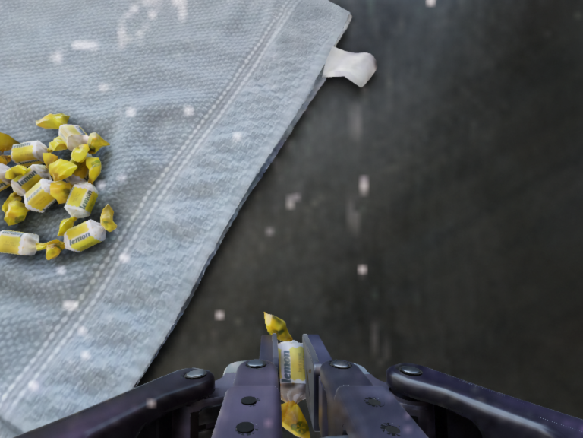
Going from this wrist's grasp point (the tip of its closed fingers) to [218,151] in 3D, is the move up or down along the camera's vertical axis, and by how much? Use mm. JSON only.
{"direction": "up", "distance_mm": 114}

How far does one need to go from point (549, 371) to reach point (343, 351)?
0.443ft

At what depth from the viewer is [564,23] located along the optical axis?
320mm

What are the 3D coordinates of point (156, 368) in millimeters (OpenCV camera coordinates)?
(-86, 94, 183)

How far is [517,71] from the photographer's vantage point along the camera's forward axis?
0.960 feet

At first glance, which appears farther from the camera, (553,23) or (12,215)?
(553,23)

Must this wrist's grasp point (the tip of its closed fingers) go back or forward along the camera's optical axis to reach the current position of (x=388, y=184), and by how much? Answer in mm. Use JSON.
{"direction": "forward", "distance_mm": 109}

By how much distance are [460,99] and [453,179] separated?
0.268ft

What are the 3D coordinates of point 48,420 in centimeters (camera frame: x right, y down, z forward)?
(-14.0, 11.6, 16.2)

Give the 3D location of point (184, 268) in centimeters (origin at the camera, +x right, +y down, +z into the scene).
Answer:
(-7.4, 3.4, 19.8)

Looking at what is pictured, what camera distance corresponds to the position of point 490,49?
0.299 metres

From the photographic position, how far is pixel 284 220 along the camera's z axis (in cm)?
22.3

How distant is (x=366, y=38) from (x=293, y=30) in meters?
0.070

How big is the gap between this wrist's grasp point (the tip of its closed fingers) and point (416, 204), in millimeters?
160

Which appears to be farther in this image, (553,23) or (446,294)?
(553,23)

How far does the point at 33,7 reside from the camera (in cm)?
26.3

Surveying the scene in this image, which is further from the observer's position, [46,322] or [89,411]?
[46,322]

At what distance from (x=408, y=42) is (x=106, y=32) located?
280mm

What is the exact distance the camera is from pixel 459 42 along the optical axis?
0.981ft

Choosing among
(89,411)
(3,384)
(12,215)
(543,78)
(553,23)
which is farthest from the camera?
(553,23)

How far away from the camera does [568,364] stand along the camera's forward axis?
210 millimetres

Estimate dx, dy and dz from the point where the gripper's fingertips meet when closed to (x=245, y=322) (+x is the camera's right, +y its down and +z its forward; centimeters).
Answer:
(-3.0, 0.7, 6.5)

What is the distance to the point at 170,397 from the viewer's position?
0.070 metres

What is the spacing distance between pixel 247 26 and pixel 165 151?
150 mm

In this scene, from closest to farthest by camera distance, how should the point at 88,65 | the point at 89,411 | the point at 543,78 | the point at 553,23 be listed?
1. the point at 89,411
2. the point at 88,65
3. the point at 543,78
4. the point at 553,23

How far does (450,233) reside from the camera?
0.233 meters

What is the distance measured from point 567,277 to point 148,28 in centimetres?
39.7
